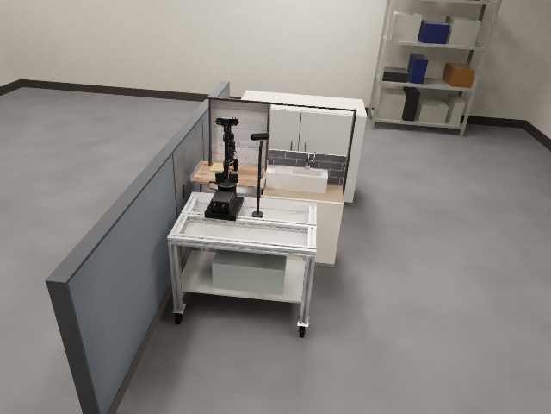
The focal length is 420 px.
measured depth of the point at x=299, y=384 ... 1.84 meters
lens-to-point at x=183, y=278 distance ... 2.12 meters
the point at x=473, y=232 distance from viewpoint ... 3.00 meters
the point at x=175, y=314 z-depth ... 2.08 meters
viewer distance to the point at x=278, y=326 ... 2.13 meters
depth reading for the point at x=34, y=349 ... 1.92 meters
